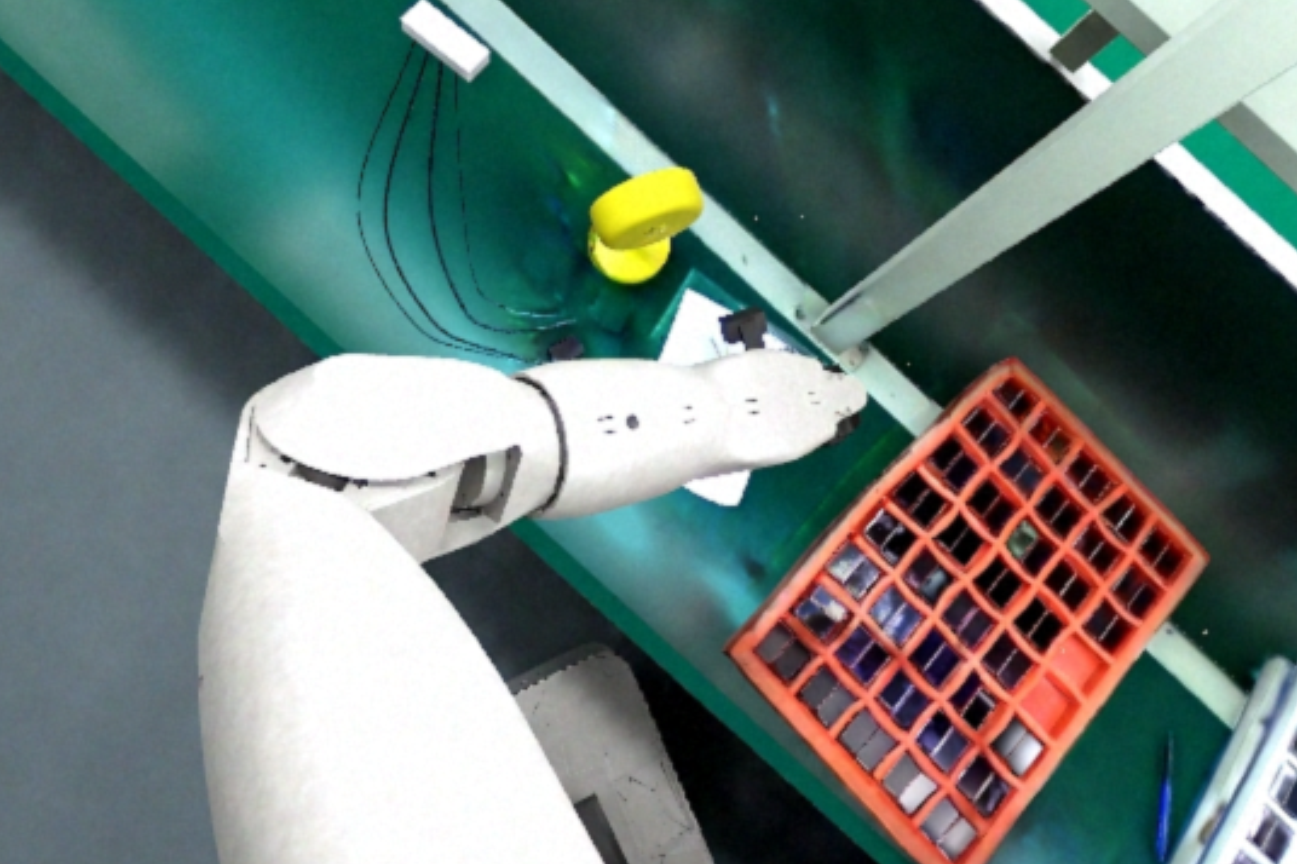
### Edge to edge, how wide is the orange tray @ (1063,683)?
0.502 m.

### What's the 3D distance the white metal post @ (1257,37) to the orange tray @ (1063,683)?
0.781 m.

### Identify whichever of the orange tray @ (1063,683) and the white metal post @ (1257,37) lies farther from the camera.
The orange tray.

